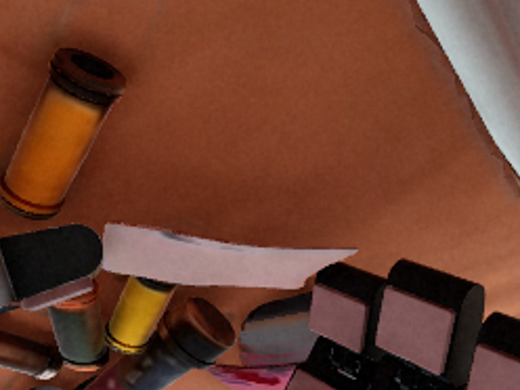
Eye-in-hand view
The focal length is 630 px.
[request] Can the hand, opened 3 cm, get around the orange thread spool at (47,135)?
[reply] yep
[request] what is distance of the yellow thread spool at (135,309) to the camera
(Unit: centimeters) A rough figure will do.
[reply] about 26 cm
